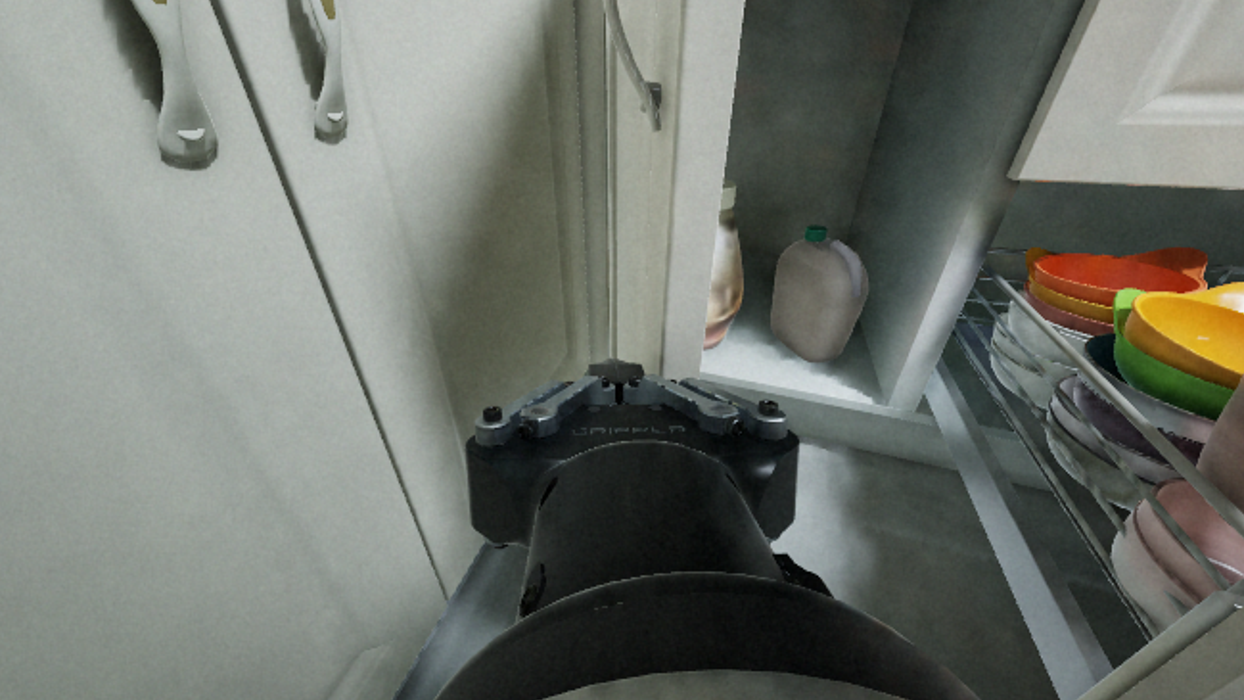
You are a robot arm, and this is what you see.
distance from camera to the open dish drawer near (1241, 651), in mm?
182 millimeters
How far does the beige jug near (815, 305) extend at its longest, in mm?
176 millimeters
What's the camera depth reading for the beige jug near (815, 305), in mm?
599 millimeters
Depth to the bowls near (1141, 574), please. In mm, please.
269 millimeters
